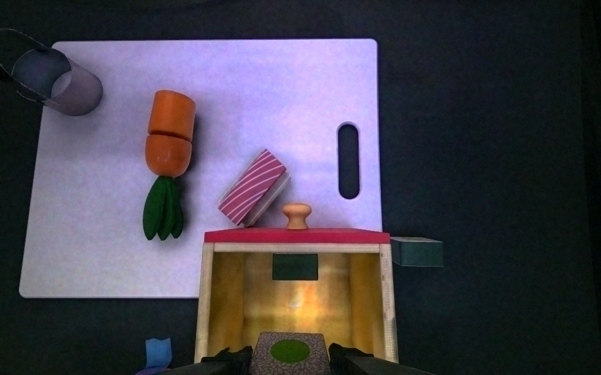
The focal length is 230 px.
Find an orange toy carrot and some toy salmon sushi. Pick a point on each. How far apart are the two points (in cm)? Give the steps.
Orange toy carrot: at (159, 217), depth ≈ 20.6 cm
Toy salmon sushi: at (267, 170), depth ≈ 20.4 cm
Offset in the image plane ≈ 10.7 cm
Depth offset = 20.6 − 20.4 = 0.2 cm
Total distance = √(offset in the image plane² + depth offset²) = √(10.7² + 0.2²) = 10.7 cm
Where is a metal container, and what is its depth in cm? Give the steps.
Pixel: (27, 70)
Edge pixels: (32, 101), (57, 49)
Span in pixels = √((57 − 32)² + (101 − 49)²) = 58 px
True span ≈ 5.6 cm
Depth = focal length × true span ÷ span in pixels = 230 × 5.6 ÷ 58 = 22.2 cm
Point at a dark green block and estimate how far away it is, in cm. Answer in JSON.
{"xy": [404, 248], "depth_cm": 19.6}
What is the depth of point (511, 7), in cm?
26.2
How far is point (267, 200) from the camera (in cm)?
21.2
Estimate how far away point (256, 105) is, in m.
0.245
